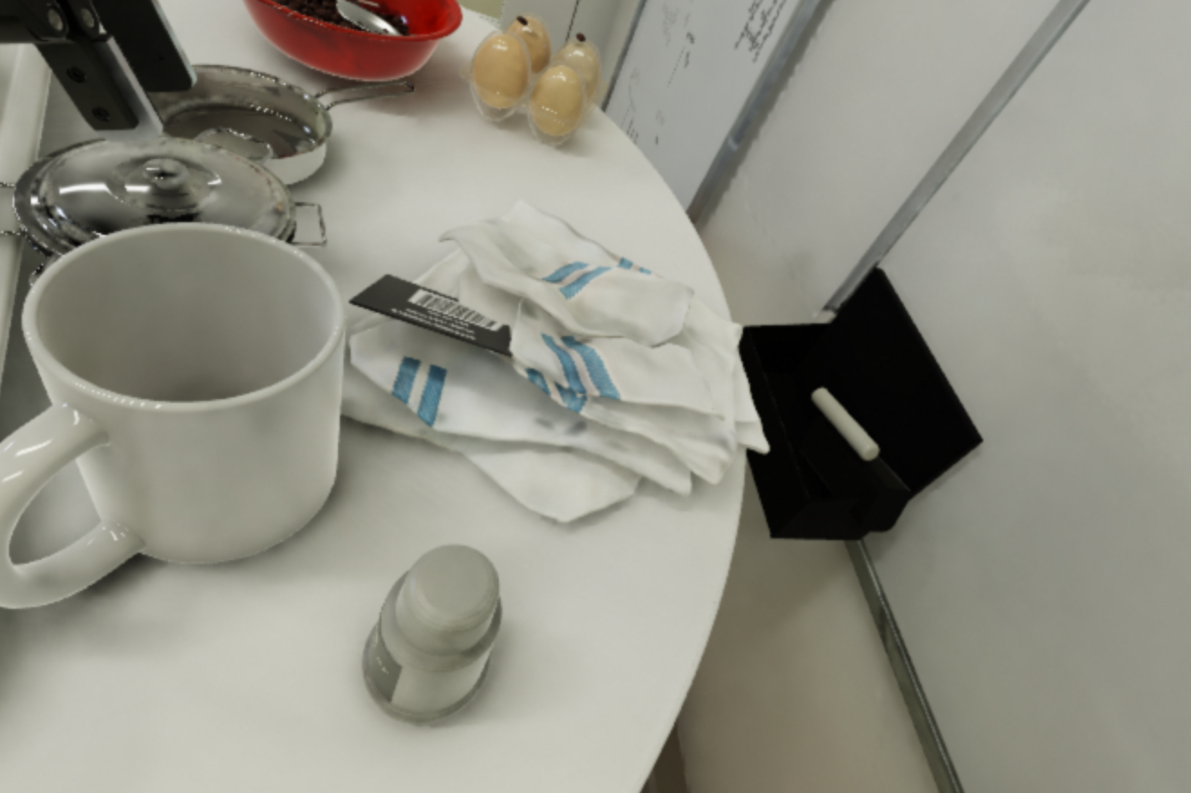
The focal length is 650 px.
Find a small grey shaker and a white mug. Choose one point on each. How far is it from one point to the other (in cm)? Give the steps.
Small grey shaker: at (405, 685), depth ≈ 21.2 cm
White mug: at (215, 457), depth ≈ 19.7 cm
Offset across the image ≈ 9.2 cm
Depth offset = 21.2 - 19.7 = 1.5 cm
Distance = sqrt(offset across the image^2 + depth offset^2) = sqrt(9.2^2 + 1.5^2) = 9.3 cm
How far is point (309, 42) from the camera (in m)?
0.441
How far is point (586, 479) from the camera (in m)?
0.313
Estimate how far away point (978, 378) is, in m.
0.505
